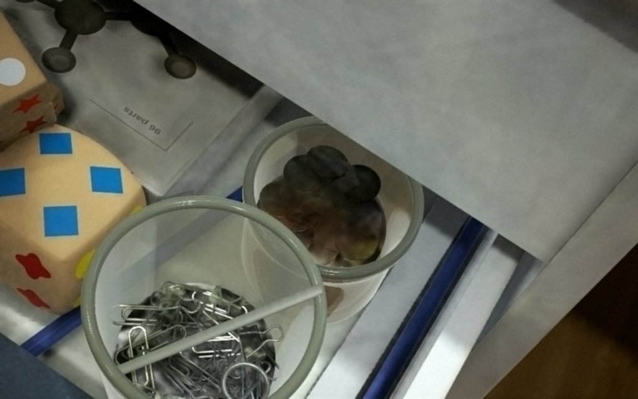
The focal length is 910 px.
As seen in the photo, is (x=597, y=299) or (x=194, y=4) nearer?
(x=194, y=4)

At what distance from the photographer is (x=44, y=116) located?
340 millimetres

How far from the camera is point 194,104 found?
0.392 m

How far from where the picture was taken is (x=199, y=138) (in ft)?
1.256

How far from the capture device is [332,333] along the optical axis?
38.9 cm

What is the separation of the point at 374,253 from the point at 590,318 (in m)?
0.751

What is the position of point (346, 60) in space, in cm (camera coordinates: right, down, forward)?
(0.9, -4.6, 30.0)

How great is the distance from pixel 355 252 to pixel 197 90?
0.330ft

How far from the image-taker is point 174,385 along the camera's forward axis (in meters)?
0.339

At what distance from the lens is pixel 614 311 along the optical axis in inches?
42.36

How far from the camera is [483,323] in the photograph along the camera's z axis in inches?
13.26

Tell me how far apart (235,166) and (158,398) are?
13.1 cm

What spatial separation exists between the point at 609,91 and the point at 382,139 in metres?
0.086

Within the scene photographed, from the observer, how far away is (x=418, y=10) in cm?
27.1

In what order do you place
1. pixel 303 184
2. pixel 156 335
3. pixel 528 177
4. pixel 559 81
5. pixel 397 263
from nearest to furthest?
1. pixel 559 81
2. pixel 528 177
3. pixel 156 335
4. pixel 303 184
5. pixel 397 263

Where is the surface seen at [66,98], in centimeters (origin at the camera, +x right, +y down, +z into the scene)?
(-10.4, -4.2, 37.8)

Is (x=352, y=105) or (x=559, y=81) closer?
(x=559, y=81)

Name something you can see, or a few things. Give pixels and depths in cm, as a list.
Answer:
- key ring (247, 364): 34.7 cm
- long blue strip (398, 357): 37.2 cm
- pale grey bar (240, 322): 32.5 cm
